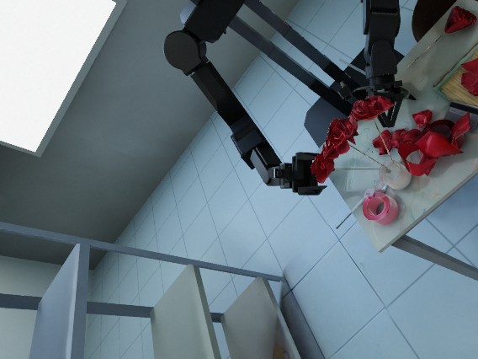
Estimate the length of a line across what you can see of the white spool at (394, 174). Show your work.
Real size: about 5.7 cm
Edge pixels: (388, 184), (401, 164)
Size in the image = sqrt((401 - 388)^2 + (184 - 164)^2) = 24 px
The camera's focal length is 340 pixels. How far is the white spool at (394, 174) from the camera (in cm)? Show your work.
Depth = focal length * real size / size in the image = 340 * 5.7 / 24 = 80.8 cm
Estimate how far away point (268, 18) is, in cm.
124.0
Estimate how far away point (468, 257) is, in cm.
131.8
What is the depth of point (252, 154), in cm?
113.3
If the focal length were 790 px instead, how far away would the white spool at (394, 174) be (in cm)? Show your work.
Depth = focal length * real size / size in the image = 790 * 5.7 / 24 = 187.6 cm
